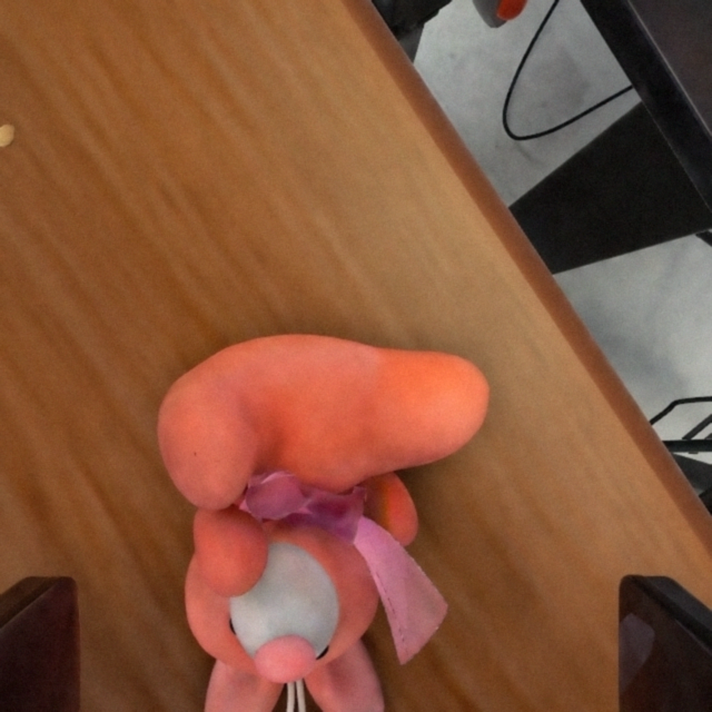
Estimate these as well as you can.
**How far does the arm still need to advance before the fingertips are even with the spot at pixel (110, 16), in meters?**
approximately 0.032m

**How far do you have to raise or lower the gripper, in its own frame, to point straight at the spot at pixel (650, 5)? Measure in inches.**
up by 5.4in

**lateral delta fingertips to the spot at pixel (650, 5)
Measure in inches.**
right by 3.4in

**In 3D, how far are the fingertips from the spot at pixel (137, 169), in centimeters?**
approximately 9.3cm

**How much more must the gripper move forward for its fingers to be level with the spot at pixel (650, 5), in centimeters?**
approximately 8.1cm

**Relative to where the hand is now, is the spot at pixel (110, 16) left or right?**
left

